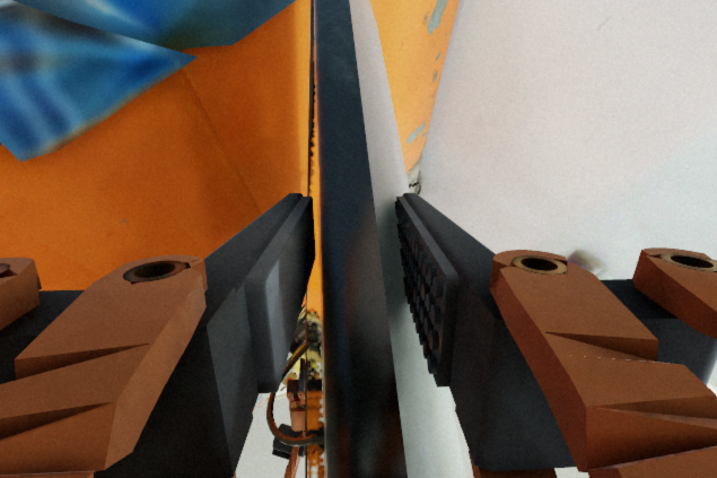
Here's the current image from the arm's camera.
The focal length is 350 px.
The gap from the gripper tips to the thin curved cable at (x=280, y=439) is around 225 mm.
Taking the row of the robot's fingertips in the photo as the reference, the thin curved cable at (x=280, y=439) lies below it.
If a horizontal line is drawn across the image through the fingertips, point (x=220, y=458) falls below it.
